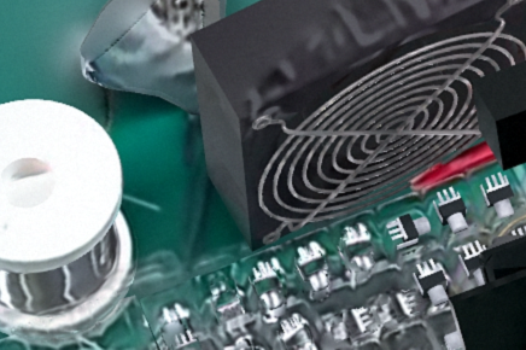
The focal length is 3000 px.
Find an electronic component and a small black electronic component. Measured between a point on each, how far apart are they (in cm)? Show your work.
Electronic component: at (397, 309), depth ≈ 113.5 cm
Small black electronic component: at (422, 227), depth ≈ 115.2 cm
Difference across the image ≈ 3.2 cm
Depth difference = 115.2 - 113.5 = 1.7 cm
Straight-line distance = sqrt(difference across the image^2 + depth difference^2) = sqrt(3.2^2 + 1.7^2) = 3.6 cm
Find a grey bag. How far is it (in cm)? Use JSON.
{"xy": [147, 28], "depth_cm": 118.0}
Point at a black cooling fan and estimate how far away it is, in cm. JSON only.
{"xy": [335, 38], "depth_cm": 106.8}
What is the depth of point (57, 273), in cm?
111.5
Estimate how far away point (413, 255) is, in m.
1.151
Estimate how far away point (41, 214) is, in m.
1.102
